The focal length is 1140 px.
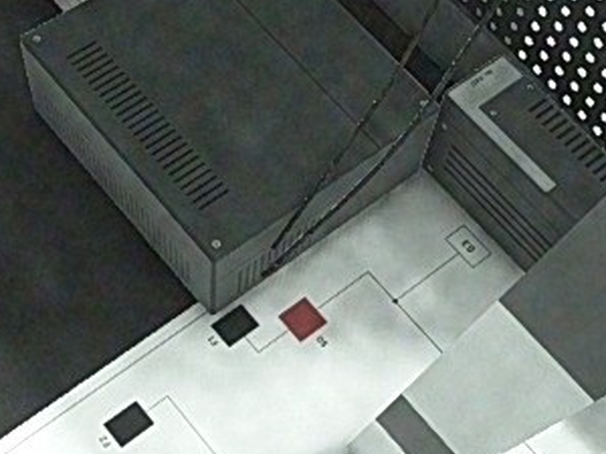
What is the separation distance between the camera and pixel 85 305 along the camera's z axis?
0.746m

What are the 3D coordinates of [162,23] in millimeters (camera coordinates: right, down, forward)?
(-92, -134, 756)

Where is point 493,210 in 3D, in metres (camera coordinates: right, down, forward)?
(0.129, -0.011, 0.770)

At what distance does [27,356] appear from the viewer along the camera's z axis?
2.384 feet

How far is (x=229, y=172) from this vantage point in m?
0.707

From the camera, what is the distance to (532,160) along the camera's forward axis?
2.358ft

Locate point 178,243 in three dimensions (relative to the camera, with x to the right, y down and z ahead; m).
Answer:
(-0.077, 0.010, 0.712)

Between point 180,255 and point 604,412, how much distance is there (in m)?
0.295

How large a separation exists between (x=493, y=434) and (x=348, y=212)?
28.1 centimetres

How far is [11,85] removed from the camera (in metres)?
0.822

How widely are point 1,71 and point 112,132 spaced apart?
0.159m

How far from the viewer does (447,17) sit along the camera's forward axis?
2.690 feet

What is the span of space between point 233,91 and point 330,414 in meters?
0.216

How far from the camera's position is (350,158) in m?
0.719

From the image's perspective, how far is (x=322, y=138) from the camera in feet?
2.376

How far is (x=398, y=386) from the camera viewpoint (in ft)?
2.420
